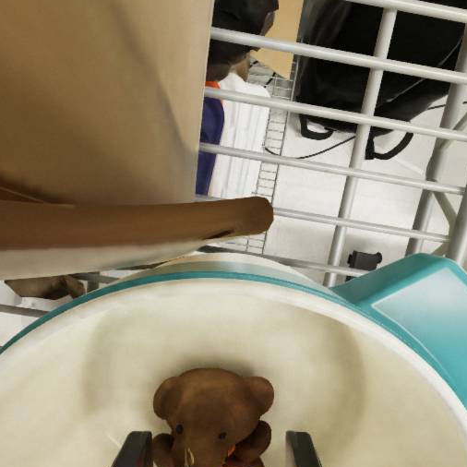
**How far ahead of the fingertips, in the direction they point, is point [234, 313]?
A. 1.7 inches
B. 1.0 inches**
B. 1.0 inches

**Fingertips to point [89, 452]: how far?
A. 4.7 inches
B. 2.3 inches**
B. 2.3 inches

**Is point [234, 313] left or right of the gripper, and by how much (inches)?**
0.2 inches to the right

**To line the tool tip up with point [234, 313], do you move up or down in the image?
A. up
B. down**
A. up

